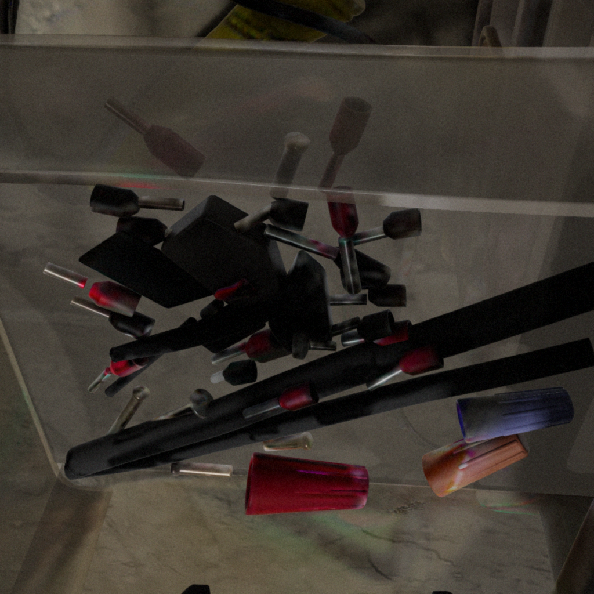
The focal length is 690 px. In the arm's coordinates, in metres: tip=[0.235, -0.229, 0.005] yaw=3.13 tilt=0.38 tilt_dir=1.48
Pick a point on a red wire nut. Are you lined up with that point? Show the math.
Red wire nut: pixel (309, 480)
Going straight down, the gripper lands at: (329, 424)
Error right in the image ≈ -0.004 m
Error up in the image ≈ -0.016 m
Image right, in the arm's axes = (cos(yaw), sin(yaw)) = (cos(3.13), sin(3.13)) = (-1.000, 0.012)
Image up, in the arm's axes = (-sin(yaw), cos(yaw)) = (-0.012, -1.000)
Move = error right × image right + error up × image up = -0.004 × (-1.000, 0.012) + (-0.016) × (-0.012, -1.000) = (0.004, 0.016) m
Goal = tip + move = (0.235, -0.229) + (0.004, 0.016) = (0.239, -0.213) m
Distance to move = √(0.004² + 0.016²) = 0.016 m
Lined up (within 0.02 m)? 0.016 < 0.02, so yes
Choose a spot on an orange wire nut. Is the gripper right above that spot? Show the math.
Orange wire nut: pixel (467, 466)
Going straight down, the gripper lands at: (329, 424)
Error right in the image ≈ 0.028 m
Error up in the image ≈ -0.008 m
Image right, in the arm's axes = (cos(yaw), sin(yaw)) = (cos(3.13), sin(3.13)) = (-1.000, 0.012)
Image up, in the arm's axes = (-sin(yaw), cos(yaw)) = (-0.012, -1.000)
Move = error right × image right + error up × image up = 0.028 × (-1.000, 0.012) + (-0.008) × (-0.012, -1.000) = (-0.028, 0.008) m
Goal = tip + move = (0.235, -0.229) + (-0.028, 0.008) = (0.207, -0.221) m
Distance to move = √((-0.028)² + 0.008²) = 0.029 m
Lined up (within 0.02 m)? 0.029 ≥ 0.02, so no
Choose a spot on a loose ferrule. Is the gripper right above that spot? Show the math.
Loose ferrule: pixel (389, 298)
Going straight down, the gripper lands at: (329, 424)
Error right in the image ≈ 0.010 m
Error up in the image ≈ 0.032 m
Image right, in the arm's axes = (cos(yaw), sin(yaw)) = (cos(3.13), sin(3.13)) = (-1.000, 0.012)
Image up, in the arm's axes = (-sin(yaw), cos(yaw)) = (-0.012, -1.000)
Move = error right × image right + error up × image up = 0.010 × (-1.000, 0.012) + 0.032 × (-0.012, -1.000) = (-0.010, -0.032) m
Goal = tip + move = (0.235, -0.229) + (-0.010, -0.032) = (0.225, -0.261) m
Distance to move = √((-0.010)² + (-0.032)²) = 0.034 m
Lined up (within 0.02 m)? 0.034 ≥ 0.02, so no
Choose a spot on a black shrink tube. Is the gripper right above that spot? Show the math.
Black shrink tube: pixel (524, 313)
Going straight down, the gripper lands at: (329, 424)
Error right in the image ≈ 0.032 m
Error up in the image ≈ 0.032 m
Image right, in the arm's axes = (cos(yaw), sin(yaw)) = (cos(3.13), sin(3.13)) = (-1.000, 0.012)
Image up, in the arm's axes = (-sin(yaw), cos(yaw)) = (-0.012, -1.000)
Move = error right × image right + error up × image up = 0.032 × (-1.000, 0.012) + 0.032 × (-0.012, -1.000) = (-0.032, -0.032) m
Goal = tip + move = (0.235, -0.229) + (-0.032, -0.032) = (0.203, -0.261) m
Distance to move = √((-0.032)² + (-0.032)²) = 0.045 m
Lined up (within 0.02 m)? 0.045 ≥ 0.02, so no
